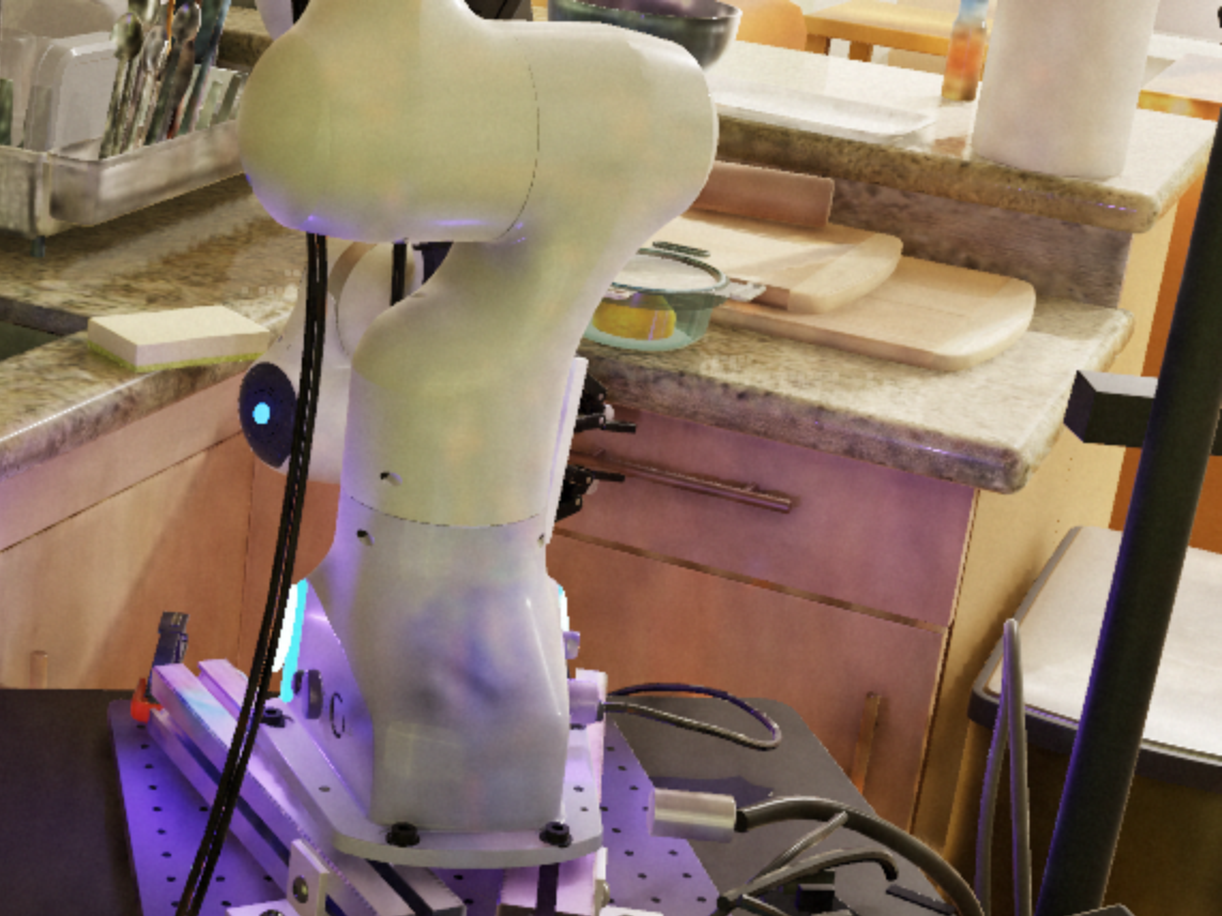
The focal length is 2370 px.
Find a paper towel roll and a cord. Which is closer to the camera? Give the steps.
Paper towel roll: at (1086, 69), depth ≈ 209.9 cm
Cord: at (715, 694), depth ≈ 150.6 cm
Compare the depths: 150.6 < 209.9
Answer: cord
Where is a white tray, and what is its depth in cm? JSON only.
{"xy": [833, 110], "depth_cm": 232.3}
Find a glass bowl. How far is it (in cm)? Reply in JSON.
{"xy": [636, 326], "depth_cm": 184.8}
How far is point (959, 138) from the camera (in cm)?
227.0
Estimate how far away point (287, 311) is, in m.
1.88
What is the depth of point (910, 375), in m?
1.88
